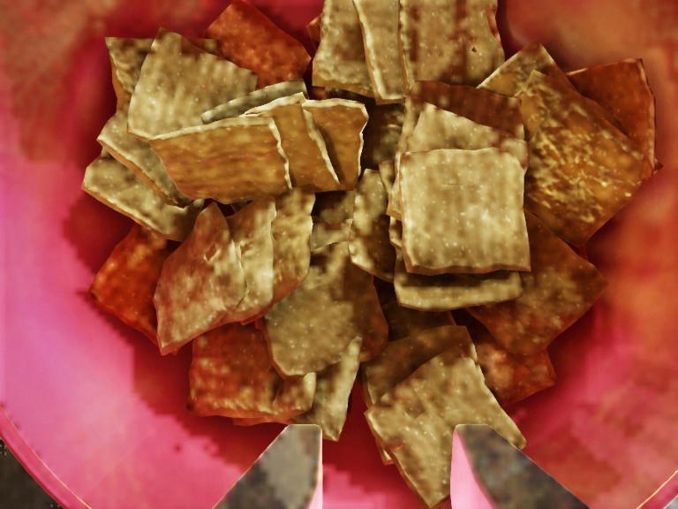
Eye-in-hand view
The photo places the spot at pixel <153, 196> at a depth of fourteen centimetres.
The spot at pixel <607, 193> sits thirteen centimetres from the camera.
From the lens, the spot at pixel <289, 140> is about thirteen centimetres away.
